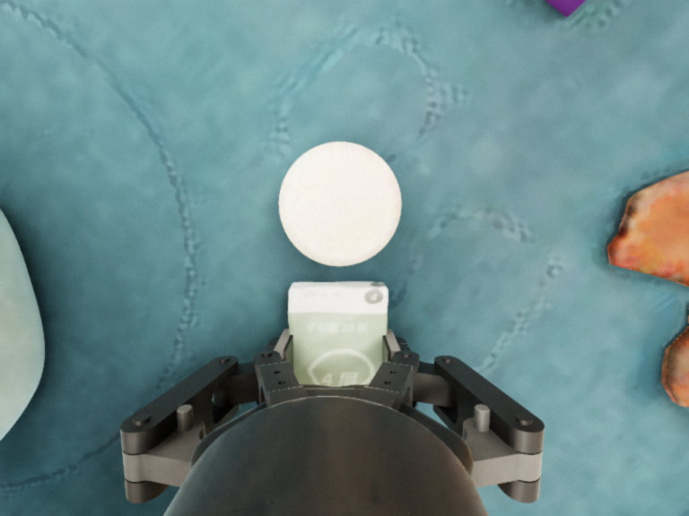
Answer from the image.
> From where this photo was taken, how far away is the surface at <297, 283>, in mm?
204 mm
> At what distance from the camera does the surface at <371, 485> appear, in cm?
5.4 cm
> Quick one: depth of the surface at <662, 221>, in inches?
7.4 in
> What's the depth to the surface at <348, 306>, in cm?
19.2 cm
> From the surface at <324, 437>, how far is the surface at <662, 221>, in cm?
22.3 cm
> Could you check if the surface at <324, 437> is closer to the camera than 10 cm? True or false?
true
